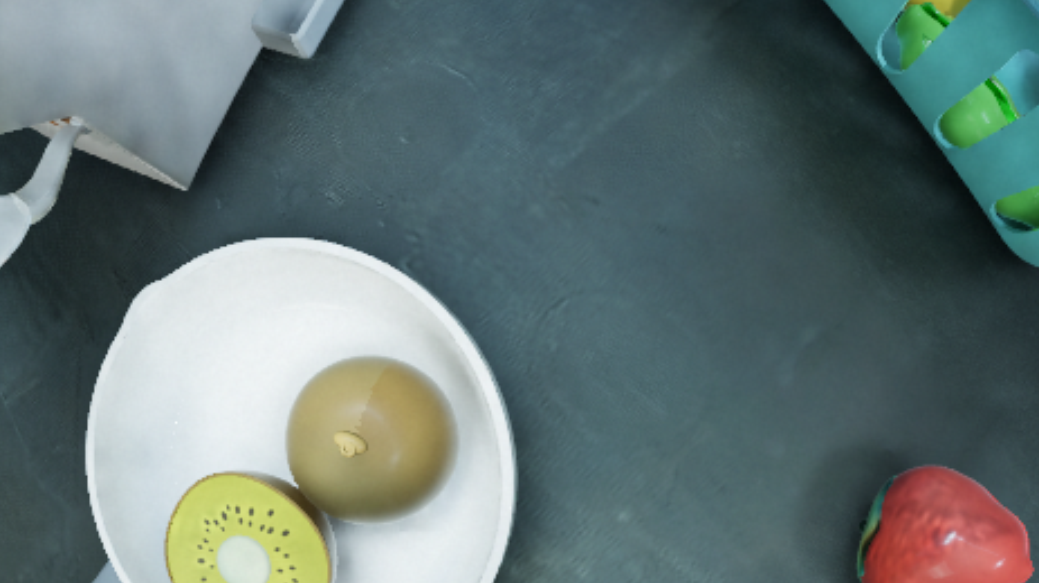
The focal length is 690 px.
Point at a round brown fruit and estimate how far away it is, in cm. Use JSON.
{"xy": [351, 415], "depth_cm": 15.9}
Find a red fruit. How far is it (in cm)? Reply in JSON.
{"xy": [968, 566], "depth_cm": 14.2}
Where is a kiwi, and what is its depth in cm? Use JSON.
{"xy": [223, 554], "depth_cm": 15.6}
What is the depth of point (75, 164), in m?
0.20
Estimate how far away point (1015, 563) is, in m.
0.14
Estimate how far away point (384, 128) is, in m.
0.21
